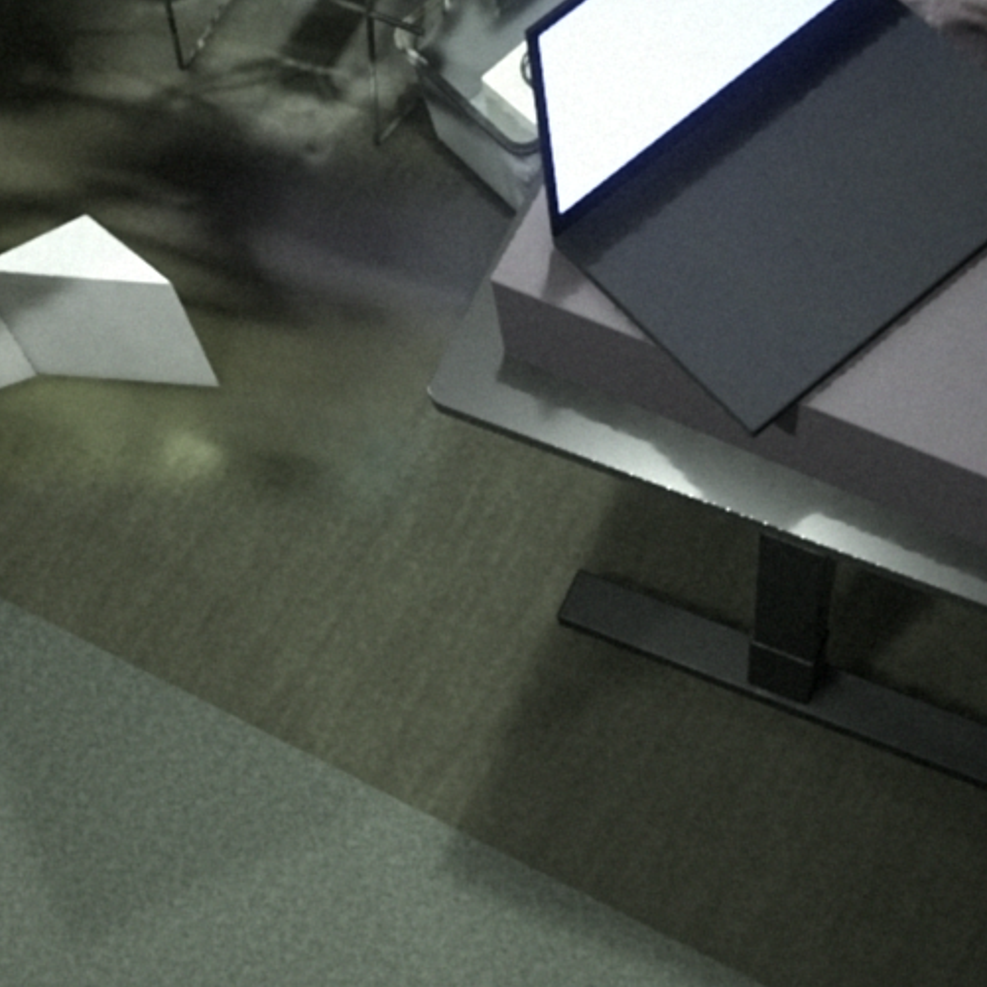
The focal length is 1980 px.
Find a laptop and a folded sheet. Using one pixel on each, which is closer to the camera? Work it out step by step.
Laptop: at (757, 243), depth ~ 156.4 cm
Folded sheet: at (125, 312), depth ~ 252.8 cm
Comparison: 156.4 < 252.8
Answer: laptop
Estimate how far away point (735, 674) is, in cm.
240.8
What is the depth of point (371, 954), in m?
2.425
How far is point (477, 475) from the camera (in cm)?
262.4
